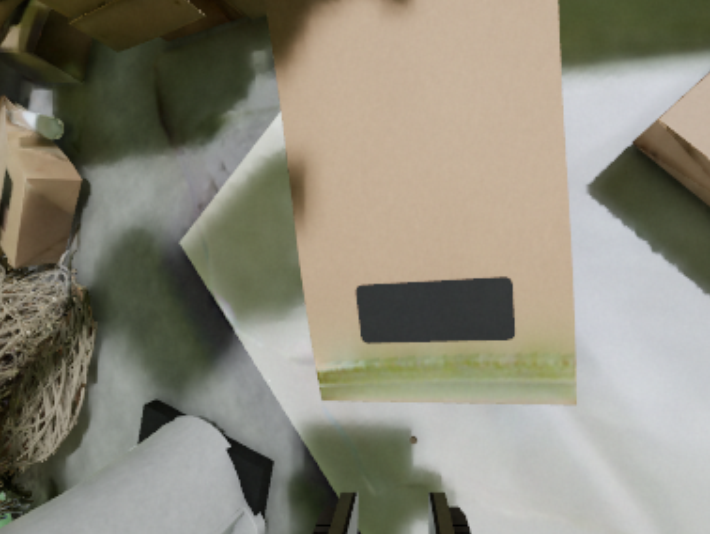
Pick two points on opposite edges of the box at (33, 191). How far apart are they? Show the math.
Physical size ~ 24.6 cm
Edges: (5, 95), (54, 259)
Size in pixels = sqrt((54 - 5)**2 + (259 - 95)**2) = 171 px
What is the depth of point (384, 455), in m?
0.296
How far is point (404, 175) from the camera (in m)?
0.167
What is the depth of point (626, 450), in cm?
23.3
